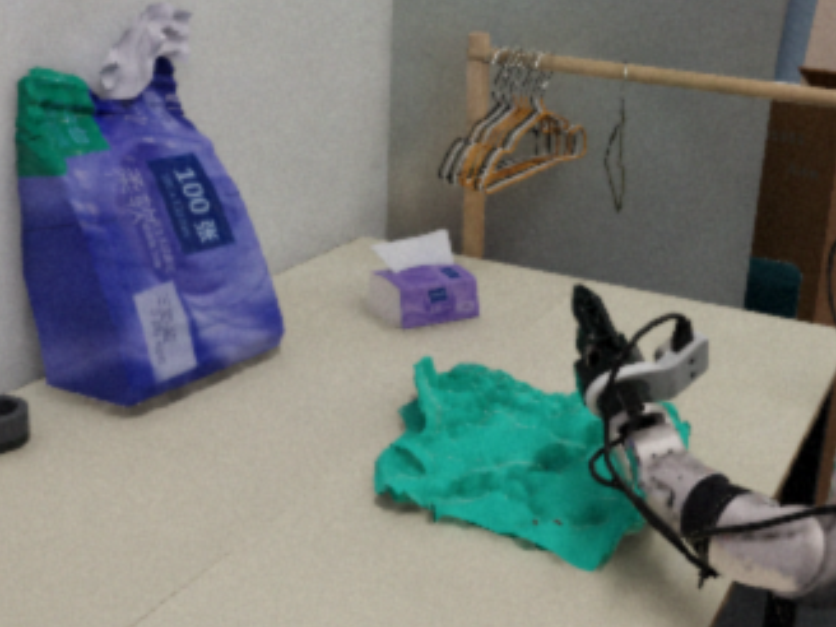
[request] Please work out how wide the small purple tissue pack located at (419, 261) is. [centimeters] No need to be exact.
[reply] 13 centimetres
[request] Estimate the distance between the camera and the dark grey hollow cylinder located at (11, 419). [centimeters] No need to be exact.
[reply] 113 centimetres
